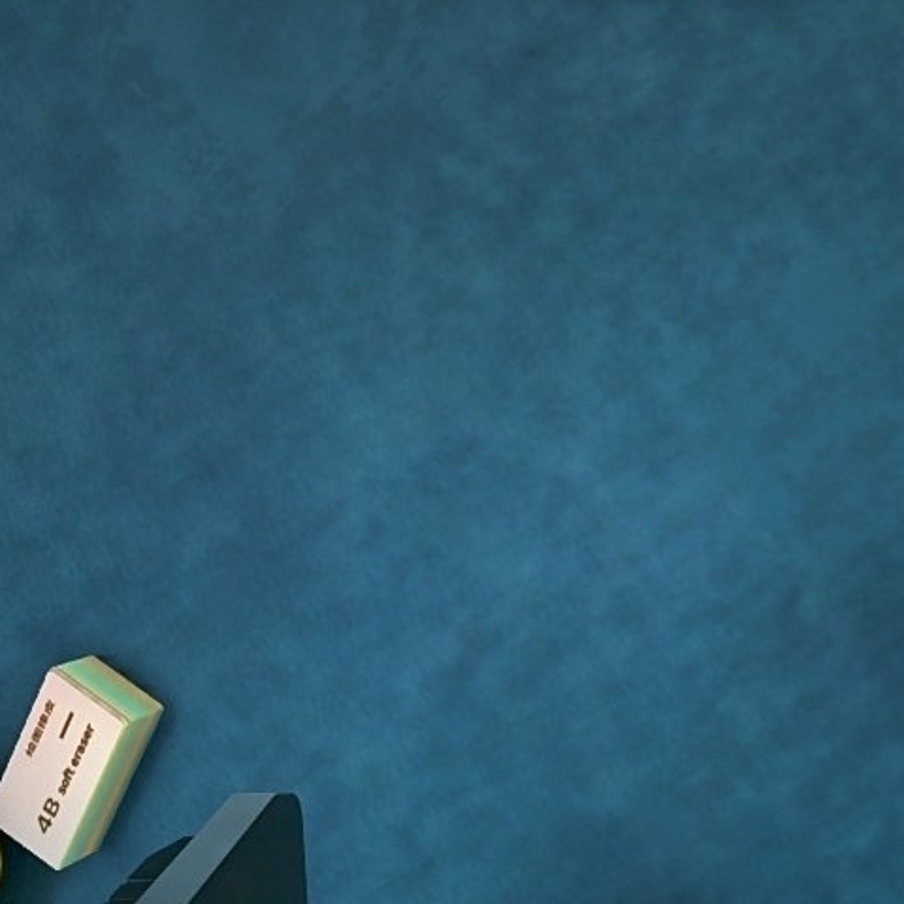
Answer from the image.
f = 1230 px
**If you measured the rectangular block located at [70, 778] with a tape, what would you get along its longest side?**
about 46mm

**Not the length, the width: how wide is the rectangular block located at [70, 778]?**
about 27mm

